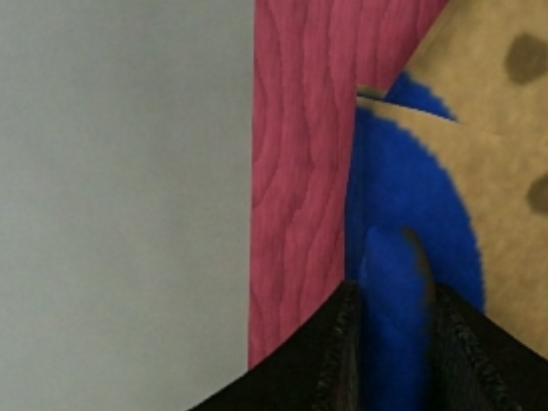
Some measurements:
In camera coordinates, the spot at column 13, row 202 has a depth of 233 millimetres.
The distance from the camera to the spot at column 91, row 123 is 210 millimetres.
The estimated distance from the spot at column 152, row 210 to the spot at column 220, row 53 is 79 millimetres.
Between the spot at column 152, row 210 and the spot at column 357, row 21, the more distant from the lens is the spot at column 152, row 210.
